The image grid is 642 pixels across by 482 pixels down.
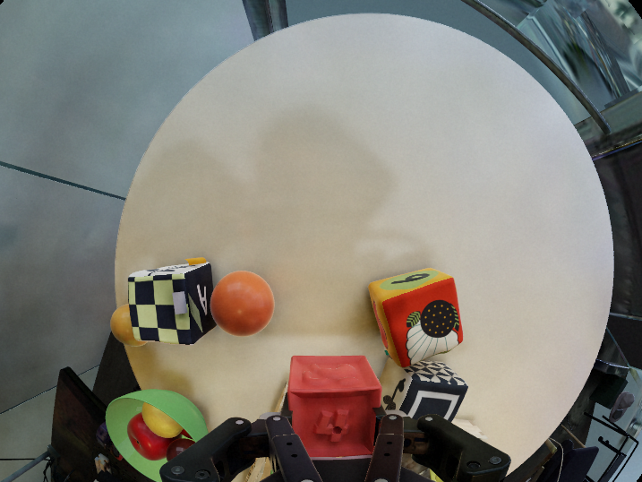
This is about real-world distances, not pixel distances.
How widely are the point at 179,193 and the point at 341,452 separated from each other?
1.098 feet

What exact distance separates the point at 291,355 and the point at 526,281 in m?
0.355

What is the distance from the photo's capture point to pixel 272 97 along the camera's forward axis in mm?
329

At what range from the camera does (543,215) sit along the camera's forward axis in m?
0.332

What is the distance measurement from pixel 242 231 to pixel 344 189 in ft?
0.437

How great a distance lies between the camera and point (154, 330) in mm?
235

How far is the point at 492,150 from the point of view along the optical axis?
1.094ft

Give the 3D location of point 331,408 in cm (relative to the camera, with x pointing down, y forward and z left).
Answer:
(9.6, 13.8, -0.7)

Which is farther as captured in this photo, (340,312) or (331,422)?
(340,312)

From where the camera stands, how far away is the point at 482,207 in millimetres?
329

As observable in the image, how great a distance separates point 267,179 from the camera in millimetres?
324

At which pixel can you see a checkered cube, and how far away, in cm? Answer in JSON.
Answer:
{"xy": [181, 312], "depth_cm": 23.2}

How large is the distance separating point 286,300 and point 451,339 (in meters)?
0.191

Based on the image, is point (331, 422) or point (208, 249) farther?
point (208, 249)

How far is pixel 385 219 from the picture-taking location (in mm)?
326

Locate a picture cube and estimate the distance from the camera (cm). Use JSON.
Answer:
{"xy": [409, 314], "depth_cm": 23.9}

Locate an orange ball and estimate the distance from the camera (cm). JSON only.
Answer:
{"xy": [232, 305], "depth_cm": 24.6}

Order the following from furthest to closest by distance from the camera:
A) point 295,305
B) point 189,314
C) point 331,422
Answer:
point 295,305 → point 189,314 → point 331,422

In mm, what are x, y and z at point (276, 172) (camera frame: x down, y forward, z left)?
(-84, 325, 55)

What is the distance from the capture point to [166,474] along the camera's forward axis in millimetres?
62
